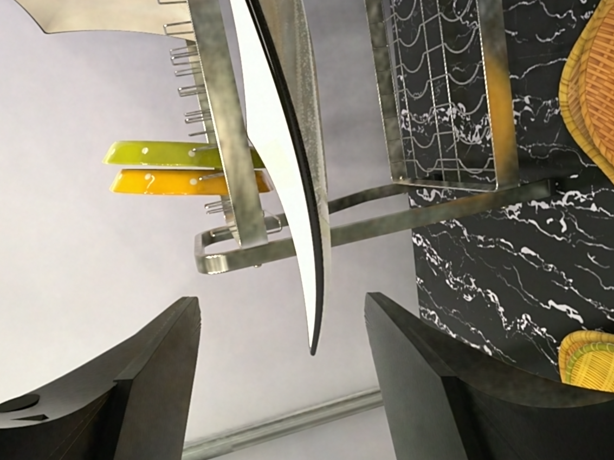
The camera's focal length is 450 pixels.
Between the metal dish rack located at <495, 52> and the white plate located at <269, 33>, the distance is 44.9 centimeters.
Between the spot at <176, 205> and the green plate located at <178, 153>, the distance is 37.4 centimeters.
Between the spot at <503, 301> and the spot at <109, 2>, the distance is 66.8 centimeters.
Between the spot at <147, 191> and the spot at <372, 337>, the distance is 37.8 centimeters.
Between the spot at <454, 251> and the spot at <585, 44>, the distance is 42.0 centimeters.
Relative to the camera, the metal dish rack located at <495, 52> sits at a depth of 48.3 centimeters.
